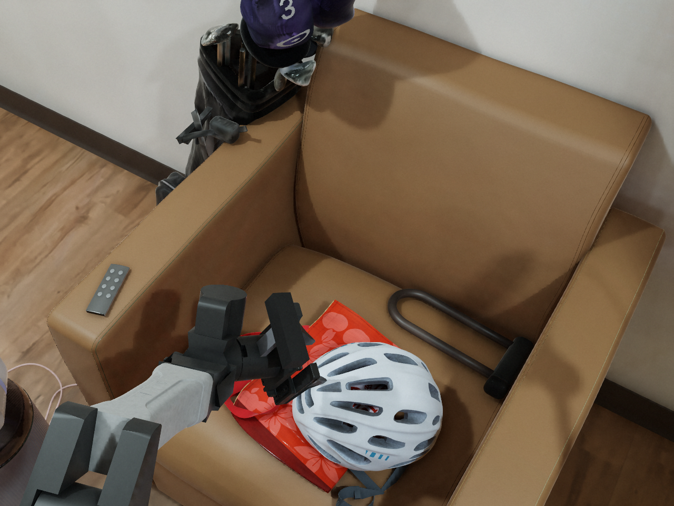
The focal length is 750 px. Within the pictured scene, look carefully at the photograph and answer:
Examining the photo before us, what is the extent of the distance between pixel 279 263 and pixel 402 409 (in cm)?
47.9

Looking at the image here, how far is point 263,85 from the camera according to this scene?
1.437 m

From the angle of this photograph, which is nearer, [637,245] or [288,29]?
[288,29]

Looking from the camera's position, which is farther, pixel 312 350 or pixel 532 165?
pixel 312 350

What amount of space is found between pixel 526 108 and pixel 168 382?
741 mm

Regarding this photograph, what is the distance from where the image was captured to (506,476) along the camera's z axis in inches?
39.18

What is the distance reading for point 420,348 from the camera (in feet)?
4.521

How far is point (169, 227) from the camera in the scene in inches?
48.97

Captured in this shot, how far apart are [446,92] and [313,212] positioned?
388mm

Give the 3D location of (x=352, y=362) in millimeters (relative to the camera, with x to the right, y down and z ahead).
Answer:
(25, 173, 1190)

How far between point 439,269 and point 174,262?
0.486 metres

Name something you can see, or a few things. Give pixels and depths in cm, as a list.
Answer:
- golf clubs (275, 33): 109.9 cm
- small flat strip (109, 283): 116.7 cm
- dark u-shaped bar (517, 347): 139.2 cm
- white helmet (354, 454): 116.8 cm

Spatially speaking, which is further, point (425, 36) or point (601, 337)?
point (425, 36)

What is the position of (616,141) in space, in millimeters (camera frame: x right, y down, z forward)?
(434, -173, 1163)

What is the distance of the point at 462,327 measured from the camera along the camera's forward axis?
4.722 feet

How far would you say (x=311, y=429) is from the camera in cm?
116.5

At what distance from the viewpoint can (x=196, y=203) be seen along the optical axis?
4.187 feet

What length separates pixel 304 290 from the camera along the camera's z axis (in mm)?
1467
